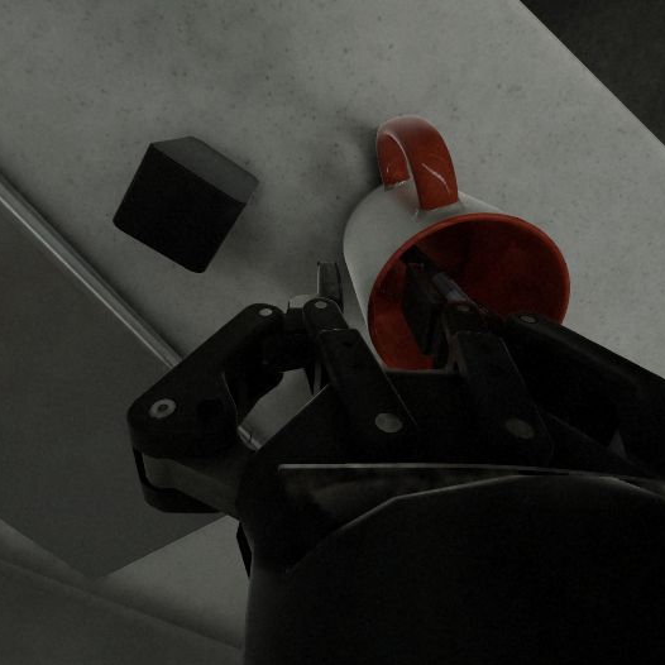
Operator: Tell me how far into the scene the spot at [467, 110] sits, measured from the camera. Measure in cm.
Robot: around 20.5 cm
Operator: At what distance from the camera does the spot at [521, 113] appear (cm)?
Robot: around 20.9 cm
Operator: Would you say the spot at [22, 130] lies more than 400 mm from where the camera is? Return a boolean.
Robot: false
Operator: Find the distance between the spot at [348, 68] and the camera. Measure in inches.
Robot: around 7.4 in
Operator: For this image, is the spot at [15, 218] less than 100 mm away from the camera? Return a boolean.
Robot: false
